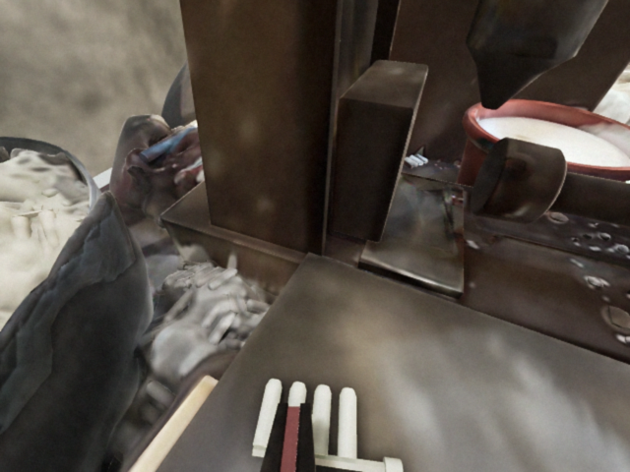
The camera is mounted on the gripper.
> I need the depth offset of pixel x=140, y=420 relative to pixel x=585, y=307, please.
-0.025 metres.
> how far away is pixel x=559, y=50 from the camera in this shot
0.128 metres.
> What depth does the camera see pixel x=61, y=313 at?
0.131 metres.
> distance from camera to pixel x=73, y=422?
0.135 metres.
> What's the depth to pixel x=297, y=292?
0.188 metres.
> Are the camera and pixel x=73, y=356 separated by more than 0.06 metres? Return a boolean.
True
